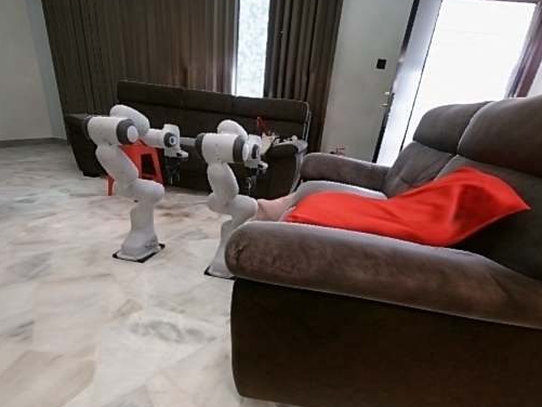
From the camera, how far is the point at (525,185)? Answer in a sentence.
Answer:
The distance from the camera to the point at (525,185) is 22.9 in.
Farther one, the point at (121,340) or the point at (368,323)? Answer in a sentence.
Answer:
Of the point at (121,340) and the point at (368,323), the one sitting further away is the point at (121,340).
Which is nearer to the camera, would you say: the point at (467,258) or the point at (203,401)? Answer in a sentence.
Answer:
Of the point at (467,258) and the point at (203,401), nearest the camera position is the point at (467,258).
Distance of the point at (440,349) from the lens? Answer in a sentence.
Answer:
The z-distance from the camera to the point at (440,349) is 19.6 in.
